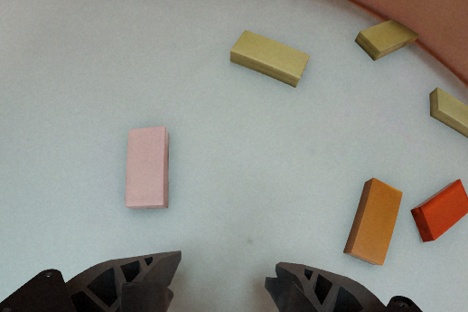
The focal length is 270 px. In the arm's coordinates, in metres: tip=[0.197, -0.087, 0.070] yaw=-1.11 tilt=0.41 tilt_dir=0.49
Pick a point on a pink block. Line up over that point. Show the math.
Pink block: pixel (154, 158)
Where the gripper would land: (228, 265)
Offset right in the picture: about -0.055 m
Offset up in the picture: about 0.065 m
Picture right, in the arm's axes = (cos(yaw), sin(yaw)) = (cos(-1.11), sin(-1.11)) = (0.445, -0.896)
Picture up, in the arm's axes = (-sin(yaw), cos(yaw)) = (0.896, 0.445)
Move = offset right * picture right + offset up * picture up = -0.055 * (0.445, -0.896) + 0.065 * (0.896, 0.445) = (0.034, 0.078) m
Target = tip + move = (0.197, -0.087) + (0.034, 0.078) = (0.231, -0.009) m
Length of the move = sqrt(0.034^2 + 0.078^2) = 0.085 m
Lined up before moving (within 0.02 m)? 0.085 >= 0.02, so no
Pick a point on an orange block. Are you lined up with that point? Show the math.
Orange block: pixel (368, 224)
Where the gripper would land: (228, 265)
Offset right in the picture: about 0.092 m
Offset up in the picture: about 0.032 m
Picture right, in the arm's axes = (cos(yaw), sin(yaw)) = (cos(-1.11), sin(-1.11)) = (0.445, -0.896)
Picture up, in the arm's axes = (-sin(yaw), cos(yaw)) = (0.896, 0.445)
Move = offset right * picture right + offset up * picture up = 0.092 * (0.445, -0.896) + 0.032 * (0.896, 0.445) = (0.070, -0.068) m
Target = tip + move = (0.197, -0.087) + (0.070, -0.068) = (0.267, -0.155) m
Length of the move = sqrt(0.070^2 + (-0.068)^2) = 0.098 m
Lined up (within 0.02 m)? 0.098 >= 0.02, so no
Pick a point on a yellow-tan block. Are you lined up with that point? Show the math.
Yellow-tan block: pixel (276, 54)
Where the gripper would land: (228, 265)
Offset right in the picture: about 0.025 m
Offset up in the picture: about 0.160 m
Picture right, in the arm's axes = (cos(yaw), sin(yaw)) = (cos(-1.11), sin(-1.11)) = (0.445, -0.896)
Picture up, in the arm's axes = (-sin(yaw), cos(yaw)) = (0.896, 0.445)
Move = offset right * picture right + offset up * picture up = 0.025 * (0.445, -0.896) + 0.160 * (0.896, 0.445) = (0.154, 0.049) m
Target = tip + move = (0.197, -0.087) + (0.154, 0.049) = (0.351, -0.038) m
Length of the move = sqrt(0.154^2 + 0.049^2) = 0.162 m
Lined up (within 0.02 m)? 0.162 >= 0.02, so no
